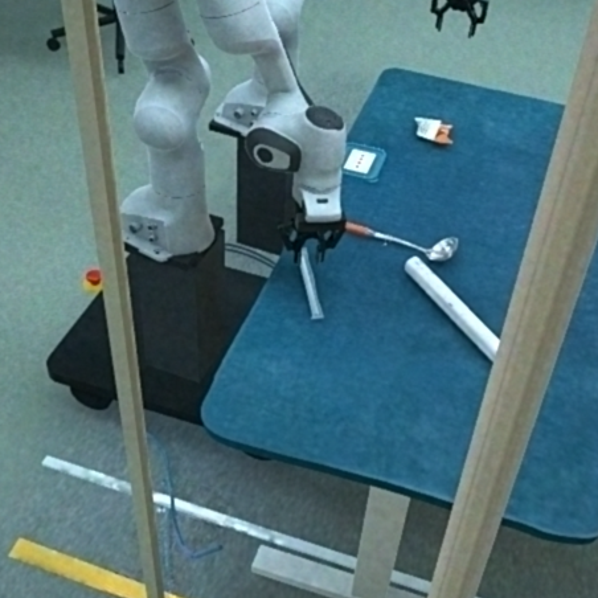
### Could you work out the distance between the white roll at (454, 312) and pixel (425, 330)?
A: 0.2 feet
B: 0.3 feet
A

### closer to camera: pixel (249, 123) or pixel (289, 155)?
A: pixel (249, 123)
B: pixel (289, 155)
B

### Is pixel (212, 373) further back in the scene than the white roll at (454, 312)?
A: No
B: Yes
B

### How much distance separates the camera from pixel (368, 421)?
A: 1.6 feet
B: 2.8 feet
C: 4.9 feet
C

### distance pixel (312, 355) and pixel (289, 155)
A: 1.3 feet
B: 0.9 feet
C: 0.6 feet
A

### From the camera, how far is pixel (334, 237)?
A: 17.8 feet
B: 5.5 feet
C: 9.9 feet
B

